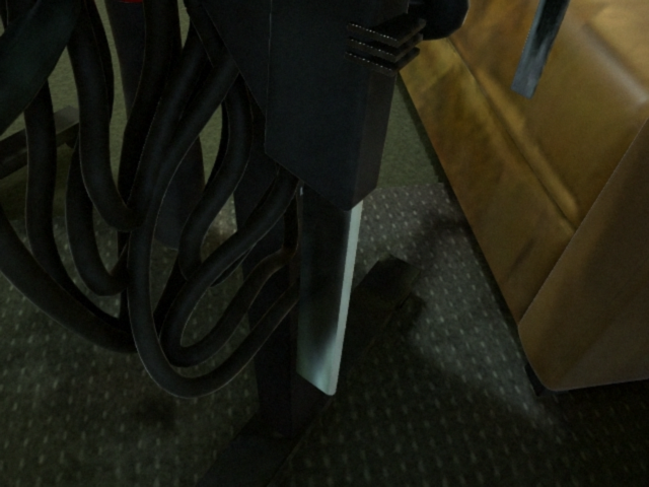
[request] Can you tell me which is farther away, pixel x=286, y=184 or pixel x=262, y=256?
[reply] pixel x=262, y=256
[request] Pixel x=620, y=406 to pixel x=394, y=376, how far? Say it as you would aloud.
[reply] thirty-three centimetres
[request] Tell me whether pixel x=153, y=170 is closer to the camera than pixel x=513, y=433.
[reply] yes
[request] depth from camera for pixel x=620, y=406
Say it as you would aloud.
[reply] seventy-six centimetres
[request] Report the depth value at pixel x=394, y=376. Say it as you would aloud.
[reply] seventy-eight centimetres
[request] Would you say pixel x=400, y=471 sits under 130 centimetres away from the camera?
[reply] yes
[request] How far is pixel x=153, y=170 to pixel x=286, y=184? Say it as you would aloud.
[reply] four centimetres
